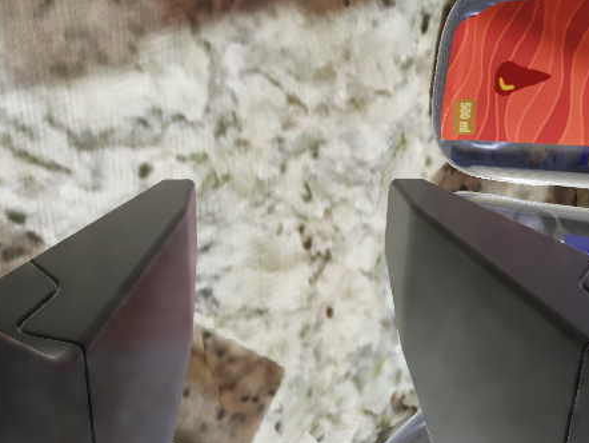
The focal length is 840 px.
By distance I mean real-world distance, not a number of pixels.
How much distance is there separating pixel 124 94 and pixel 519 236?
0.465 feet

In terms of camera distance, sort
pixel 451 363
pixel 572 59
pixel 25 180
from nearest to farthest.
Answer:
pixel 451 363
pixel 25 180
pixel 572 59

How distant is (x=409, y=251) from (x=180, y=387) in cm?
3.0

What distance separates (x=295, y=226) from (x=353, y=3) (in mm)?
67

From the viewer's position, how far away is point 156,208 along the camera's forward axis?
0.296ft

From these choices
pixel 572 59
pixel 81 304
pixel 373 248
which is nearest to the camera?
pixel 81 304

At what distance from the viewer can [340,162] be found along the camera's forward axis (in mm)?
246

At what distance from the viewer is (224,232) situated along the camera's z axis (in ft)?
0.742

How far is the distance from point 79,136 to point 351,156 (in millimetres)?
85

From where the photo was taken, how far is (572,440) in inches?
2.42

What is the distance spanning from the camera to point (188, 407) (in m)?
0.226

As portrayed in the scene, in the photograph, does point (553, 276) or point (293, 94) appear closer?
point (553, 276)

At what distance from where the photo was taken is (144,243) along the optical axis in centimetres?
7.8

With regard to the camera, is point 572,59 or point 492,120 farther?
point 492,120

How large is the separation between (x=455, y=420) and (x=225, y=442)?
160mm

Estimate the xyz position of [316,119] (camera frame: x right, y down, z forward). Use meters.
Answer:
(0.006, -0.029, 0.240)

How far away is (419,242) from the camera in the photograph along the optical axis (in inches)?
3.60

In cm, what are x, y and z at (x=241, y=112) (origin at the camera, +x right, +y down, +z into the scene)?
(-1.4, -2.9, 22.5)

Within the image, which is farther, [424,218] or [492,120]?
[492,120]

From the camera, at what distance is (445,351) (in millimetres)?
86

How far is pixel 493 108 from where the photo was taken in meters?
0.236

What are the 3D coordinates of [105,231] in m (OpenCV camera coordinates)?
(-0.019, 0.001, 0.082)
